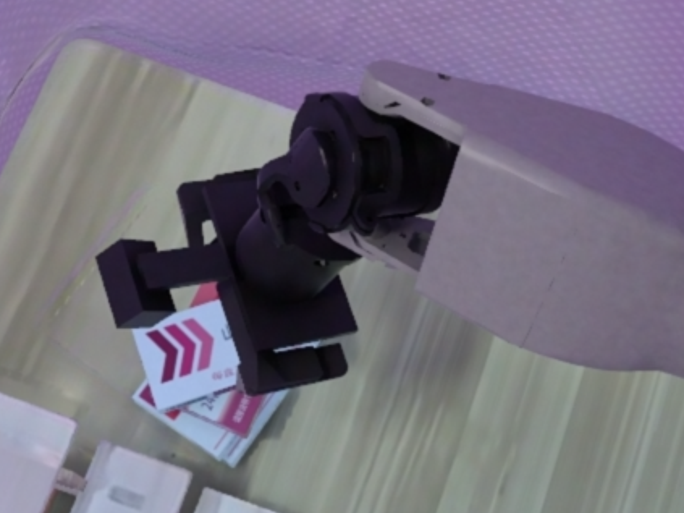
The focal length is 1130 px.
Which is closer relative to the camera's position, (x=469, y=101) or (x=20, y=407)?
(x=469, y=101)

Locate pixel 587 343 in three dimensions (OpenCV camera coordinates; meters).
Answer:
(0.113, 0.040, 0.515)

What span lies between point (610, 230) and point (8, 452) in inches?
15.55

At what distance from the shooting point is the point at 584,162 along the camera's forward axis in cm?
50.0

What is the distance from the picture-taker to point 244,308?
0.628 metres

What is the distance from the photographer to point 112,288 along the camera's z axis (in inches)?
23.67

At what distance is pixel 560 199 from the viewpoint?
484 mm

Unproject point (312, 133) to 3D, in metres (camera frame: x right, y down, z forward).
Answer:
(-0.013, -0.057, 0.527)

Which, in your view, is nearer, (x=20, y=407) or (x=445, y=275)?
(x=445, y=275)

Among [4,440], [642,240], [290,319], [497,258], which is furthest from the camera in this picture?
[4,440]

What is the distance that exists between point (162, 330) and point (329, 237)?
0.799ft

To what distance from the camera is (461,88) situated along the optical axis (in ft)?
1.746

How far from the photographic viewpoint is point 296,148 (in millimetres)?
544

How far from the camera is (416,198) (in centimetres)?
54.6

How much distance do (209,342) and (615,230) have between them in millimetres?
382

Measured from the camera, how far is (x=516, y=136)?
0.506 m

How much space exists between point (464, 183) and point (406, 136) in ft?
0.144

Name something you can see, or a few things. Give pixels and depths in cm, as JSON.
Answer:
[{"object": "red pill box", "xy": [227, 410], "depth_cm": 79.2}]
